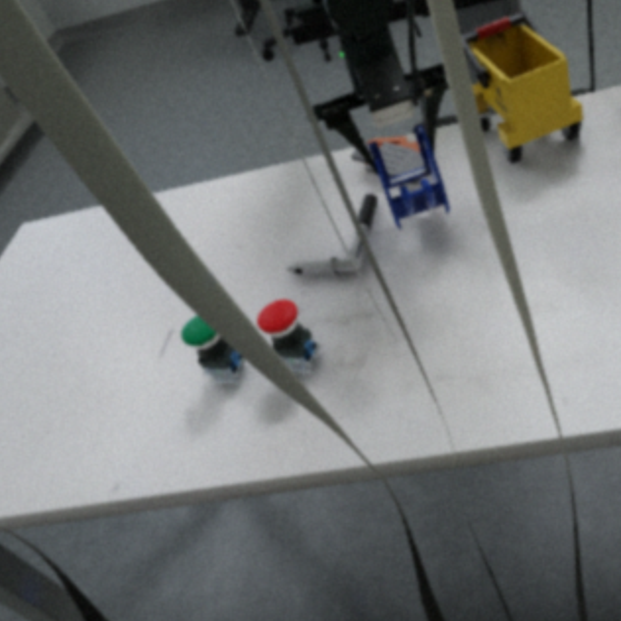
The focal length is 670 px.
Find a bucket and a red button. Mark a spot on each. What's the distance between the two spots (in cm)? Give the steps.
Bucket: at (533, 77), depth ≈ 77.3 cm
Red button: at (285, 335), depth ≈ 65.0 cm
Difference across the image ≈ 38.7 cm
Depth difference = 77.3 - 65.0 = 12.3 cm
Distance = sqrt(difference across the image^2 + depth difference^2) = sqrt(38.7^2 + 12.3^2) = 40.6 cm
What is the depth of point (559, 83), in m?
0.79
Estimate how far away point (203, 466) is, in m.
0.63
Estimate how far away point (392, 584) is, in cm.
125.6
